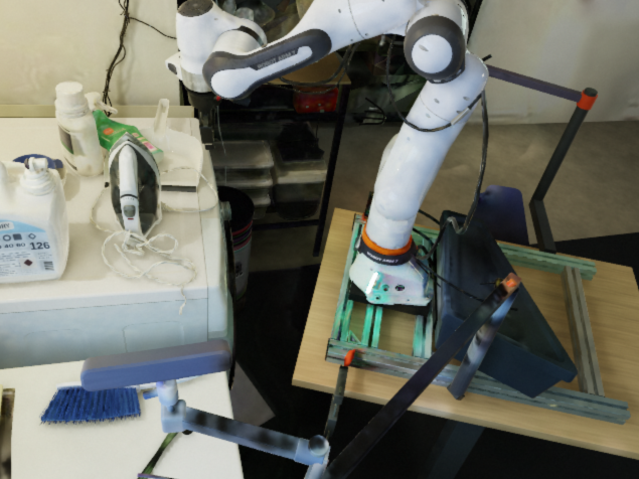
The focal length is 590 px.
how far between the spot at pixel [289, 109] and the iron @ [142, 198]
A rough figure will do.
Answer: 1.1 metres
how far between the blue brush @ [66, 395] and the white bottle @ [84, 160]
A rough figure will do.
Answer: 0.6 metres
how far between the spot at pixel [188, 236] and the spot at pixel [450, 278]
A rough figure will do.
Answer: 0.6 metres
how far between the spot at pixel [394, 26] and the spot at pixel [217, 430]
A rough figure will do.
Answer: 0.8 metres
